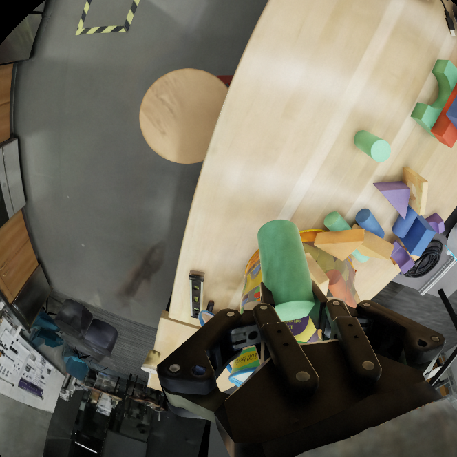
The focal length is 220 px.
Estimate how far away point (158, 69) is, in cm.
96.0
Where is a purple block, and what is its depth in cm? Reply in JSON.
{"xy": [402, 192], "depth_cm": 35.2}
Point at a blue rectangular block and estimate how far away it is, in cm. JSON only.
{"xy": [416, 237], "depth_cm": 39.0}
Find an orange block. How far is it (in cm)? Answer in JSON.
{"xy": [422, 182], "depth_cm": 29.8}
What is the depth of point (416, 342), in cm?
7.5
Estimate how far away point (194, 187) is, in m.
1.505
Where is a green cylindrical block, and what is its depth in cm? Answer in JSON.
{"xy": [286, 285], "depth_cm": 14.1}
